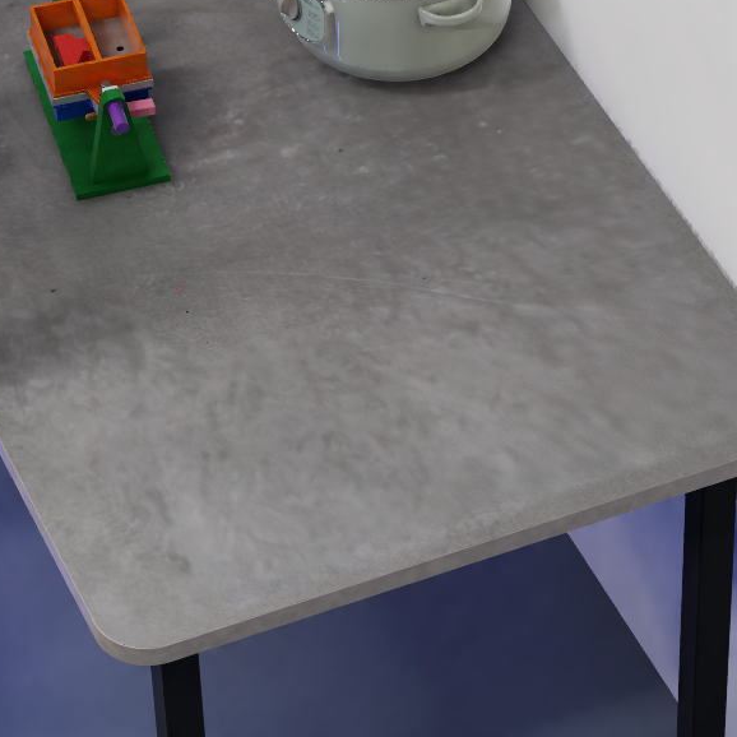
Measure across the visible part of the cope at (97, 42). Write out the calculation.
Actual span ≈ 11.0 cm
Edges: (40, 64), (136, 29)
Apparent span = √((136 - 40)² + (64 - 29)²) = 102 px
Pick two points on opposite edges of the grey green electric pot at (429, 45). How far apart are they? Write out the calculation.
Actual span ≈ 25.7 cm
Edges: (276, 0), (509, 11)
Apparent span = √((509 - 276)² + (11 - 0)²) = 233 px
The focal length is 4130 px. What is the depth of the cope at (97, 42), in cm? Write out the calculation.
Depth = focal length × actual span / apparent span = 4130 × 11.0 / 102 = 445.4 cm
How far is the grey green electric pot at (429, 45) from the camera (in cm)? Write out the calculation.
Depth = focal length × actual span / apparent span = 4130 × 25.7 / 233 = 455.5 cm
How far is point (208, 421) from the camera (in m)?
4.169
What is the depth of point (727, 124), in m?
4.160
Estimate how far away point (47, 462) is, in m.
4.142
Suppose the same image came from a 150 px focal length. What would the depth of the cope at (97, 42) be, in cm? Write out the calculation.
Depth = focal length × actual span / apparent span = 150 × 11.0 / 102 = 16.2 cm
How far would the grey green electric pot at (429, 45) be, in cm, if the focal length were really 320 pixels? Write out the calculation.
Depth = focal length × actual span / apparent span = 320 × 25.7 / 233 = 35.3 cm
